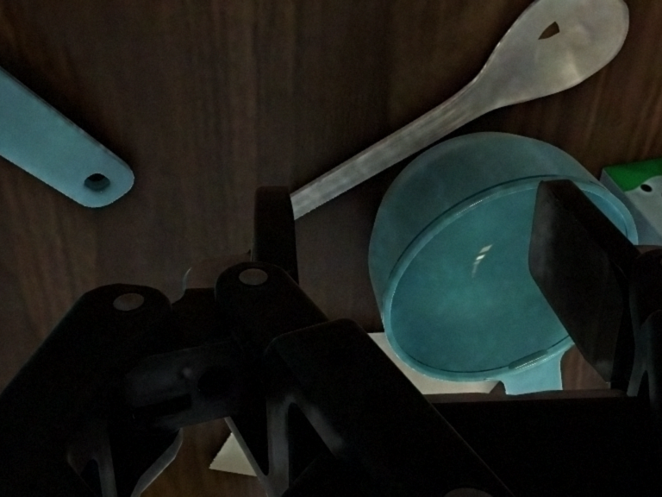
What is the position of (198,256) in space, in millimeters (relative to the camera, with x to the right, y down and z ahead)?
(-51, 3, 308)

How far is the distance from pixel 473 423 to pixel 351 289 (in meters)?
0.243

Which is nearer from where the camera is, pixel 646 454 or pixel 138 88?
pixel 646 454

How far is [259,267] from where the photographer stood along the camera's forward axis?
0.124 meters

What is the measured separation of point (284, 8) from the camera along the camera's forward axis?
25.4 centimetres

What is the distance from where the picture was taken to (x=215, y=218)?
11.76 inches

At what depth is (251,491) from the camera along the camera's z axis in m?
0.413

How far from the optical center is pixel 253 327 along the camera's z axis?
11.0cm

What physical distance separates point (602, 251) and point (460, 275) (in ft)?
0.641

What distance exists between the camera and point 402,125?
29.3 cm

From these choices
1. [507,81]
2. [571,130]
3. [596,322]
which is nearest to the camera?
[596,322]

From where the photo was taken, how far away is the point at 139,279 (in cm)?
30.8

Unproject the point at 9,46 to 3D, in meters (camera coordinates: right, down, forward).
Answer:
(-0.097, -0.061, 0.240)

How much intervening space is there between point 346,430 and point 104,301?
0.047 metres

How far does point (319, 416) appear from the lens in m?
0.089

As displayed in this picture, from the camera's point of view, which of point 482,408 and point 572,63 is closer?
point 482,408
